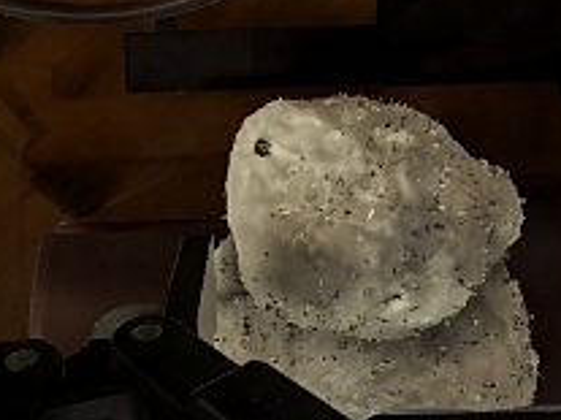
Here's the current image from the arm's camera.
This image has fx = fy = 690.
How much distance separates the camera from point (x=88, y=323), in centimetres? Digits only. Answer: 22.0
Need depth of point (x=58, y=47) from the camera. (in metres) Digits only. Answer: 0.834
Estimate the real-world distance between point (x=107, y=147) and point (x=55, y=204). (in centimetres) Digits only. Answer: 9.4
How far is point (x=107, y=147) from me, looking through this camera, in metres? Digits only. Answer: 0.851
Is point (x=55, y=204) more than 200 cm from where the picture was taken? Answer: no
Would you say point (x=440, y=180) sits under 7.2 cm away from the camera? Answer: no
